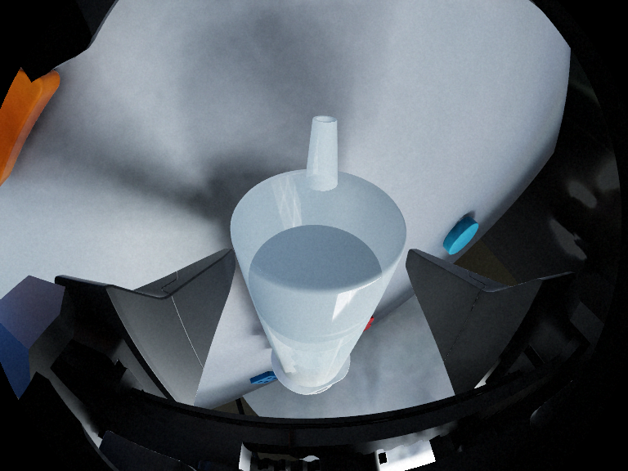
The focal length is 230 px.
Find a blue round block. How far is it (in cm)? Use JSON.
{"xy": [464, 233], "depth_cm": 23.4}
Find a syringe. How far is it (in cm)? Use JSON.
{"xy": [300, 283], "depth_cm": 6.4}
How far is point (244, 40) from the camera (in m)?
0.060
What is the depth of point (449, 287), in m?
0.077
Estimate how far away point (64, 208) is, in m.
0.064
